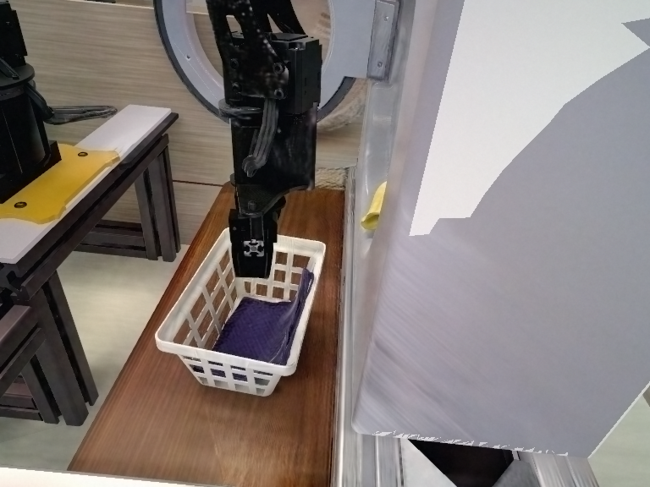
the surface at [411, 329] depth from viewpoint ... 0.23 metres
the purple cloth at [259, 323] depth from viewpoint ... 0.40 metres
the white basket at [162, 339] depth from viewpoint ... 0.31 metres
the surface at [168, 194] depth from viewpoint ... 0.62 metres
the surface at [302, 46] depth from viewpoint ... 0.22 metres
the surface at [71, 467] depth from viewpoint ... 0.29 metres
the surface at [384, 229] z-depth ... 0.22 metres
